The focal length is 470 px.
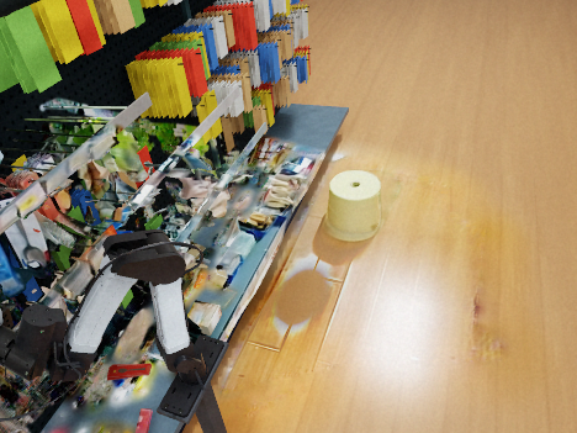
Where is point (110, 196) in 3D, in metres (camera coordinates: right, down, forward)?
(-0.510, -0.056, 1.302)

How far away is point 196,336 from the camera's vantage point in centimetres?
164.5

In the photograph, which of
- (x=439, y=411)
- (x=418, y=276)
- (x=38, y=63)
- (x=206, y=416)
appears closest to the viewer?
(x=38, y=63)

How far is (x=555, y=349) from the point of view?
1.773m

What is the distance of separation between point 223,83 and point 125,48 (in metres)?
0.431

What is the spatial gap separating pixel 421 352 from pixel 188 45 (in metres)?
1.392

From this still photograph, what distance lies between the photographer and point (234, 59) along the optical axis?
2088 mm

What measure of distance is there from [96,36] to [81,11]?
6.6cm

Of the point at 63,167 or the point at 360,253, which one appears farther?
the point at 360,253

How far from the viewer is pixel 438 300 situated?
6.492 feet

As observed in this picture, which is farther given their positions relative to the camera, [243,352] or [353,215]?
[353,215]

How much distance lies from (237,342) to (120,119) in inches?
42.60

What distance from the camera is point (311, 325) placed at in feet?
6.311

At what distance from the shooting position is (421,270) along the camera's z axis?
2.110m

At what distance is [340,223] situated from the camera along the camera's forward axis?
2.329m

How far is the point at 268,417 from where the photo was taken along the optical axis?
1634 millimetres

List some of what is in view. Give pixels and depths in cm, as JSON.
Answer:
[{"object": "pale yellow cylinder", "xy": [354, 216], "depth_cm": 226.5}]

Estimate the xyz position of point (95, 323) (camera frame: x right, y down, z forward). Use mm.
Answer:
(-344, 192, 814)
